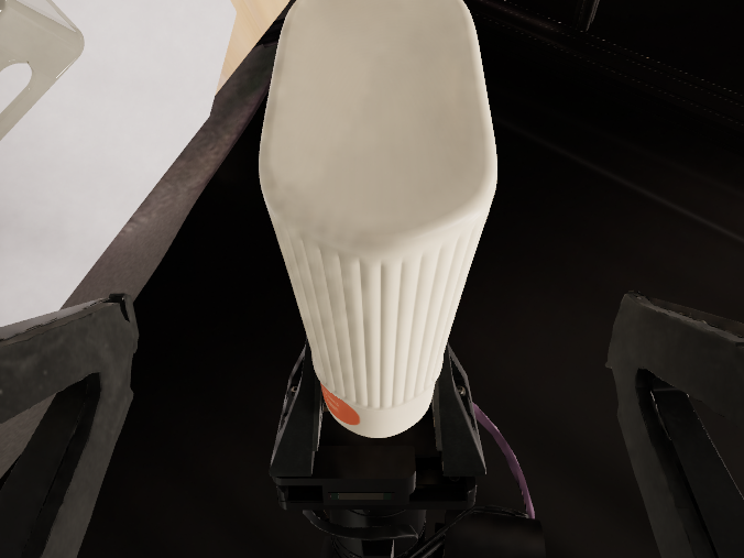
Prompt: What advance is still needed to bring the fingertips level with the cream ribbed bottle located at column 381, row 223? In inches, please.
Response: 1.0 inches

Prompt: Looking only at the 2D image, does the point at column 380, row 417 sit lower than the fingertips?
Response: yes

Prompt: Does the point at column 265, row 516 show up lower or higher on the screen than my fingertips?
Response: lower

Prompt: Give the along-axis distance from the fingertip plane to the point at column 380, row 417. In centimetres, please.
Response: 7.9 centimetres

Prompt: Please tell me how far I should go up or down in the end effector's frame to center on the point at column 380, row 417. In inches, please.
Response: down 4.1 inches

